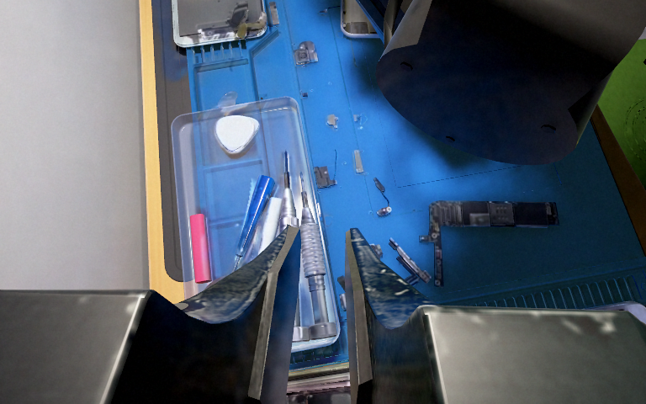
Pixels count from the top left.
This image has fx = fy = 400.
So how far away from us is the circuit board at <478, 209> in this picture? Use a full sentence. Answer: The circuit board at <478, 209> lies at roughly 28.3cm from the camera.
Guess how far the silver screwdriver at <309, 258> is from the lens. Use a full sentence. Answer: The silver screwdriver at <309, 258> is at a depth of 25.7cm.
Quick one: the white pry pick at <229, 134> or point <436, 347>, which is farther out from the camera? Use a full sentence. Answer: Given point <436, 347> and the white pry pick at <229, 134>, the farther one from the lens is the white pry pick at <229, 134>.
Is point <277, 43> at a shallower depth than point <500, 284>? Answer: No.
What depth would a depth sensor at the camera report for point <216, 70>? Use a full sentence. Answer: The camera depth at point <216, 70> is 32.7cm.
